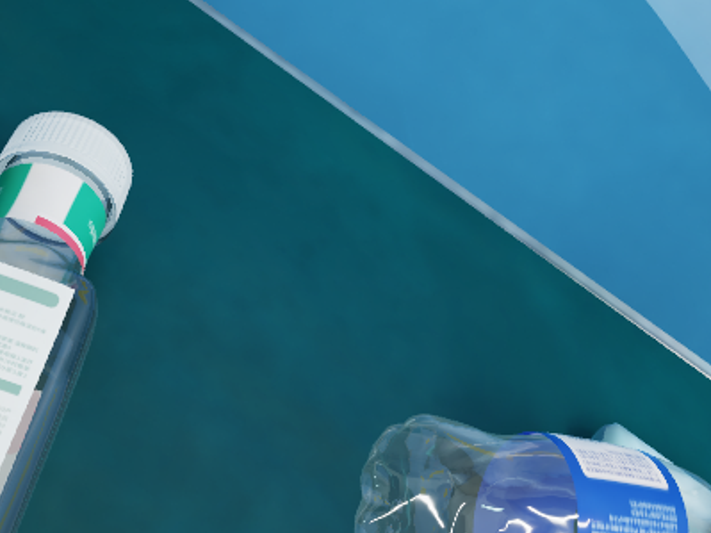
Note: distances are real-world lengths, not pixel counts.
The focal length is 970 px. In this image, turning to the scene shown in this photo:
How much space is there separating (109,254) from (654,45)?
260mm

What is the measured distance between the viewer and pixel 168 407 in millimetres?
319

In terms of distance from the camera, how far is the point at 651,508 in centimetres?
29.5

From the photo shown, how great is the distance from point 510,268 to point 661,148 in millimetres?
100

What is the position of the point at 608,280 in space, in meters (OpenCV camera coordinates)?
(0.136, 0.008, 0.518)

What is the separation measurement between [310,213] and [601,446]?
0.16 metres

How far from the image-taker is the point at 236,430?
1.062 ft

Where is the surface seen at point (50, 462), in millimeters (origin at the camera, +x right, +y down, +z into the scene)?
(-92, 59, 290)

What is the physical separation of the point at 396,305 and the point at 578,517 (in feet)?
0.44

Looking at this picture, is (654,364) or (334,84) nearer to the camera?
(654,364)

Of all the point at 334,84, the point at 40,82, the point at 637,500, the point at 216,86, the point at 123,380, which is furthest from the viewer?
the point at 334,84

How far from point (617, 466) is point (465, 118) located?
0.25 m

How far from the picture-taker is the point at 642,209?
487 mm

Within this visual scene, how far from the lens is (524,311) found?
42.3 centimetres

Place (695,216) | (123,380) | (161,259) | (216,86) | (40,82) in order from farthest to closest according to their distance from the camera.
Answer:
(695,216), (216,86), (40,82), (161,259), (123,380)

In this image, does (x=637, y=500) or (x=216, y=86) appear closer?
(x=637, y=500)

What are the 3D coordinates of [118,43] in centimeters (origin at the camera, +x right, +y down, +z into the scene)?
(-10.3, -9.7, 42.3)

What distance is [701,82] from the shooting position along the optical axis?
44.0cm

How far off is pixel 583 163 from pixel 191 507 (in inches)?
11.05

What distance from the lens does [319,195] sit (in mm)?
416

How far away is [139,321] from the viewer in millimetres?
336

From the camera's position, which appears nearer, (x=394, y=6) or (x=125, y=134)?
(x=125, y=134)

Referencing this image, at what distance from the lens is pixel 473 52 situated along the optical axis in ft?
1.58
